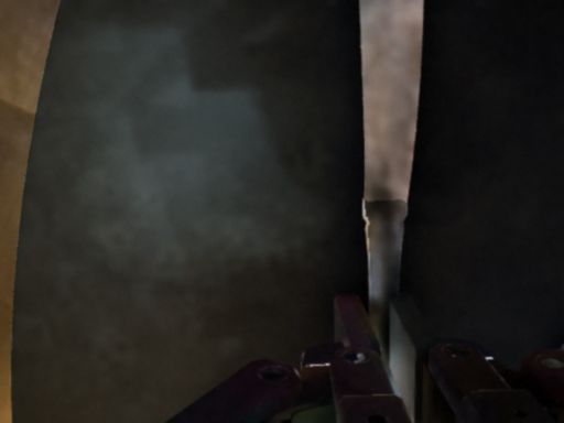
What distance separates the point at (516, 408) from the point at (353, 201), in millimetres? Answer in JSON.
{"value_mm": 92}
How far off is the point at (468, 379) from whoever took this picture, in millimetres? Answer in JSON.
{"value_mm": 113}
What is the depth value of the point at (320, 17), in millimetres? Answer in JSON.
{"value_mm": 166}
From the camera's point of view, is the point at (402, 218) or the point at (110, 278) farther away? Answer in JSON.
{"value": "point at (110, 278)"}
